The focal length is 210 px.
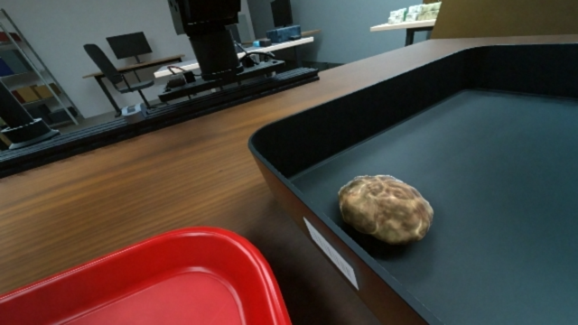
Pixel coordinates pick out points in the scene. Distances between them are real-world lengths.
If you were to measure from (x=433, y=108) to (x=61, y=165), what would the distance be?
42.7 centimetres

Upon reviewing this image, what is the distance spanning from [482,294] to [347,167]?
0.09 m

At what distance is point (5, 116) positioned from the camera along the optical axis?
0.27 metres

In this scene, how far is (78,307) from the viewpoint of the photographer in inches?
3.69

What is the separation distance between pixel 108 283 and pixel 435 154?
202mm

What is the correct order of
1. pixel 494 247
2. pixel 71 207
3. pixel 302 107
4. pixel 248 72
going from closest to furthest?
pixel 494 247
pixel 71 207
pixel 302 107
pixel 248 72

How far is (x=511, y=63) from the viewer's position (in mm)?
200

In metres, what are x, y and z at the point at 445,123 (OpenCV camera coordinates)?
(0.135, -0.034, 0.180)

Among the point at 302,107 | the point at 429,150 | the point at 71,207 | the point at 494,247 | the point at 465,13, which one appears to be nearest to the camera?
the point at 494,247

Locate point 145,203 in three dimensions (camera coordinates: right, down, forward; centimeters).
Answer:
(-11.1, 3.2, 16.2)

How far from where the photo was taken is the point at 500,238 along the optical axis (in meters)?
0.09

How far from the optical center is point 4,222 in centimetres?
17.4

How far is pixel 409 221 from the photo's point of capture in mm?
85

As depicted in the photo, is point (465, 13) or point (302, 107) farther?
point (465, 13)

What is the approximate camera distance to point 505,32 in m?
0.43

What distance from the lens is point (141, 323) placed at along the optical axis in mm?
86

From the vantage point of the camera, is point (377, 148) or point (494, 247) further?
point (377, 148)

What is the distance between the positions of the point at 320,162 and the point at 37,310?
164mm

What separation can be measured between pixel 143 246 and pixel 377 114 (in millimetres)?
184

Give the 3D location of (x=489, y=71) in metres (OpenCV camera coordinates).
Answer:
(0.205, -0.093, 0.215)

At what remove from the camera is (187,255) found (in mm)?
102

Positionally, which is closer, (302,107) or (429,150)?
(429,150)

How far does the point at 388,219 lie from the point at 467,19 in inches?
25.12
